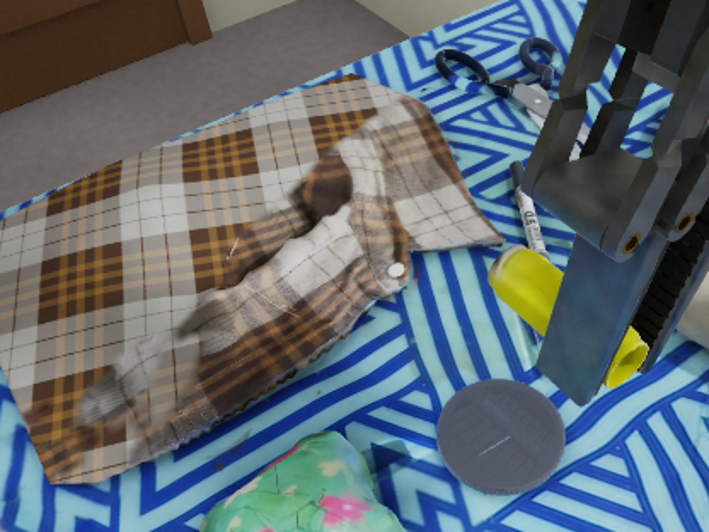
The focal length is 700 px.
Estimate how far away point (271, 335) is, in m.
0.394
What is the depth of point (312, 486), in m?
0.304
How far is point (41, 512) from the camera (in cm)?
34.6
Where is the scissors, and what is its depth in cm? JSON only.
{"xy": [534, 103], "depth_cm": 51.0}
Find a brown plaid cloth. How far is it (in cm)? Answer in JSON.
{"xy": [227, 297], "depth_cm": 40.8}
